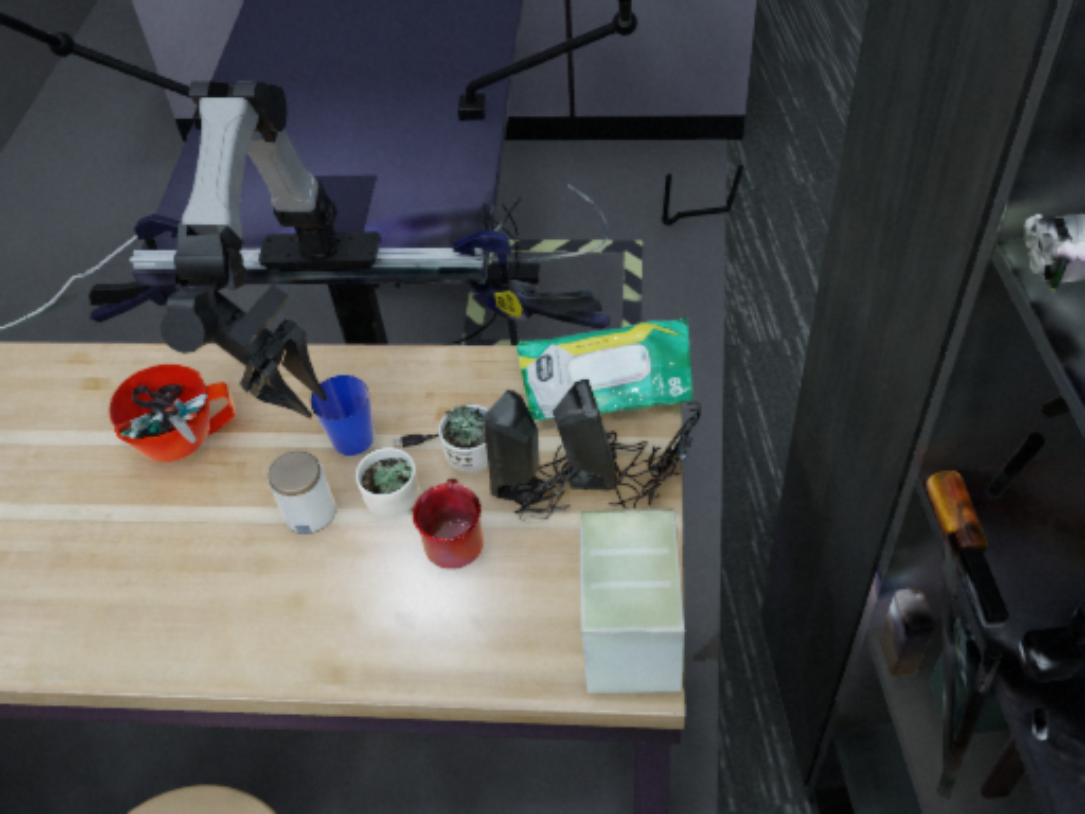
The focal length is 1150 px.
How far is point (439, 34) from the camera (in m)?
2.380
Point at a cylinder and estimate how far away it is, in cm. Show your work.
Position in the image: (299, 492)
Opposite edges: (286, 454), (317, 531)
Apparent size = √((317 - 286)² + (531 - 454)²) = 83 px
Physical size ≈ 11.7 cm
Distance from the camera = focal length · physical size / apparent size = 1150 · 11.7 / 83 = 162.1 cm
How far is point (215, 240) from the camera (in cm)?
145.8
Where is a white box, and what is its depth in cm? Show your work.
Position in the image: (632, 562)
Opposite edges: (630, 508), (633, 692)
Apparent size = √((633 - 630)² + (692 - 508)²) = 184 px
Physical size ≈ 22.0 cm
Distance from the camera = focal length · physical size / apparent size = 1150 · 22.0 / 184 = 137.5 cm
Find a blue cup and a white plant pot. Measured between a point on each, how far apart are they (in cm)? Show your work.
Blue cup: pixel (350, 408), depth ≈ 165.2 cm
White plant pot: pixel (382, 494), depth ≈ 152.0 cm
Gap across the image ≈ 13.2 cm
Depth gap = 165.2 - 152.0 = 13.2 cm
Straight-line distance = √(gap across the image² + depth gap²) = √(13.2² + 13.2²) = 18.7 cm
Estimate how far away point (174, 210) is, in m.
2.079
